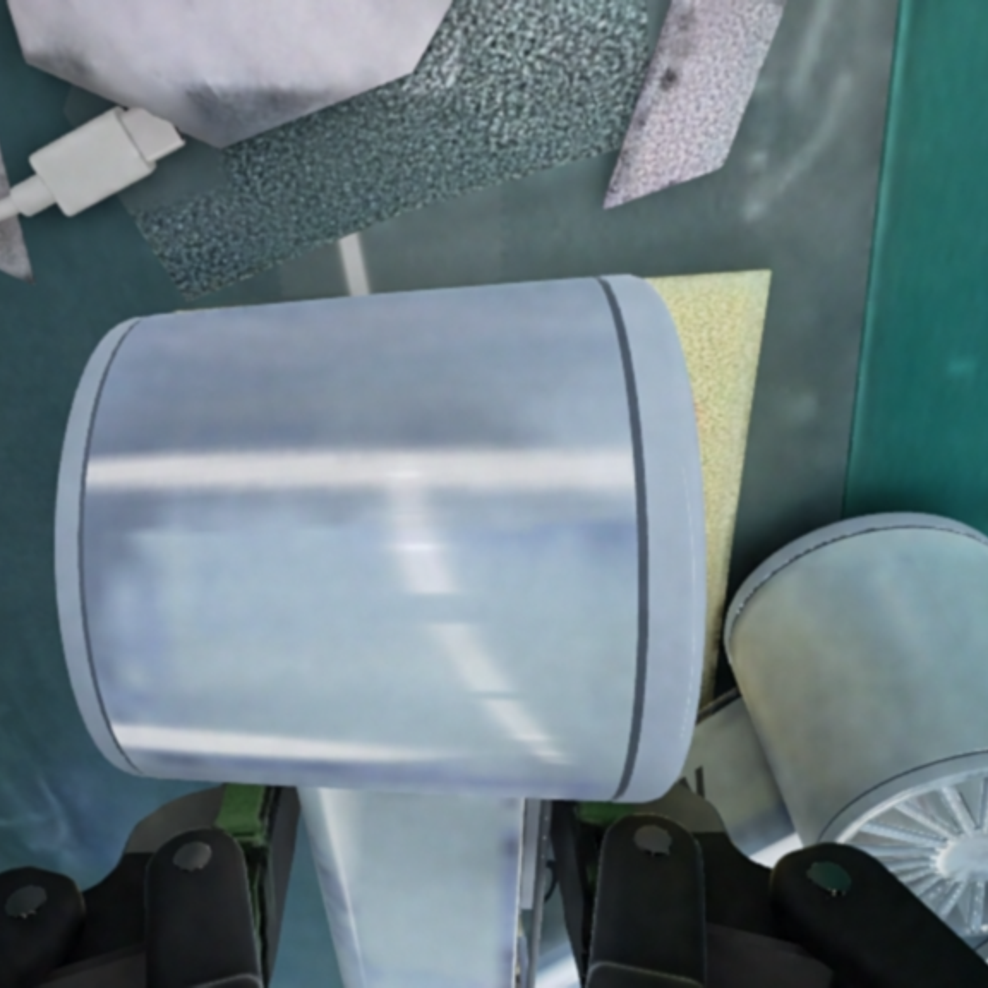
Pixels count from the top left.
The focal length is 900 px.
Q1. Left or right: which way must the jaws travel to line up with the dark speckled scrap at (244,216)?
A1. Left, as far as I can tell.

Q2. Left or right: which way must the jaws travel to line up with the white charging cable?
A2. Left, as far as I can tell.

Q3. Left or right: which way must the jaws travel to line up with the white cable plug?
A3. Left, as far as I can tell.

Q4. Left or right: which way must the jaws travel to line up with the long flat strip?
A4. Right, as far as I can tell.

